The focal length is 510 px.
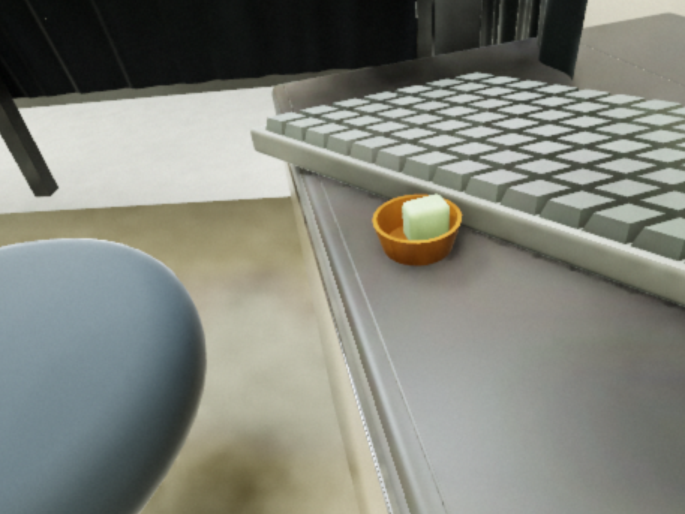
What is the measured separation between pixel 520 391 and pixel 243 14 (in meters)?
1.247

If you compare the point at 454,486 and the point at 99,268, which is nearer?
the point at 454,486

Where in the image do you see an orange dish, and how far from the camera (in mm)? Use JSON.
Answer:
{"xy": [390, 242], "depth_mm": 229}

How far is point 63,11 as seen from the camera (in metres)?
1.246

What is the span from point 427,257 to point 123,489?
0.172 m

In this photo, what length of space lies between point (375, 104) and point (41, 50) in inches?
52.91

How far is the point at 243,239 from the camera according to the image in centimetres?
118.0

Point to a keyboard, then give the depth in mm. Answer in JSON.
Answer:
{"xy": [639, 179], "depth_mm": 225}

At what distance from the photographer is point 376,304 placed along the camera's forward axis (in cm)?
21.9

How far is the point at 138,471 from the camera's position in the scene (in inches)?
9.16

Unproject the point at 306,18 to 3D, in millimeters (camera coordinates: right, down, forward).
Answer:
(-86, -570, 1211)

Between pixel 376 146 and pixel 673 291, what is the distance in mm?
157

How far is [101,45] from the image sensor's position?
1.296 metres

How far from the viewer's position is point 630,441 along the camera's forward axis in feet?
0.513

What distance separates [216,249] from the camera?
115.9cm

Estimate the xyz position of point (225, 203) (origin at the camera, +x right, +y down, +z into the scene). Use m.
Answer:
(-0.306, -0.141, 1.325)

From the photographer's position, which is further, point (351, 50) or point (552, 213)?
point (351, 50)

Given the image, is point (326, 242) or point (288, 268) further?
point (288, 268)

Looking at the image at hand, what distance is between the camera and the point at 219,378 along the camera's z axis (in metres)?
0.852
